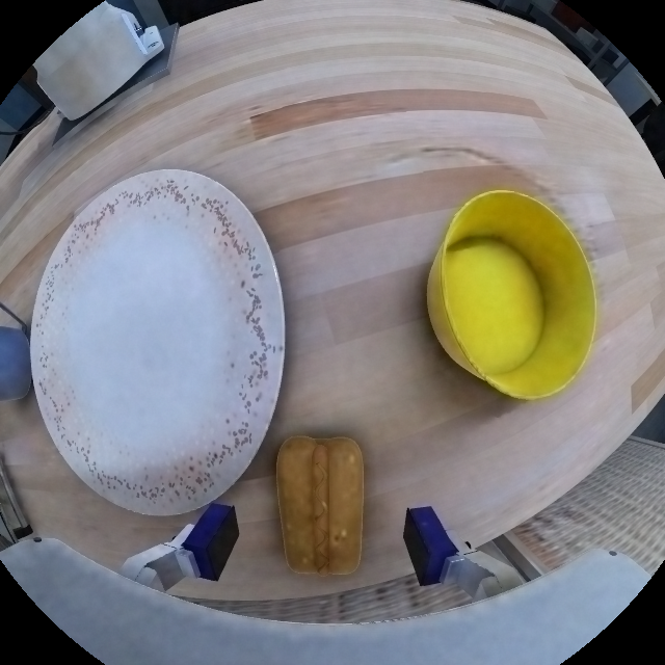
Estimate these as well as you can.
sensor-to-yellow bowl at pixel 502,266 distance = 16.7 centimeters
the white plate at pixel 177,263 observed depth = 16.7 centimeters
pixel 175,543 depth value = 7.2 centimeters
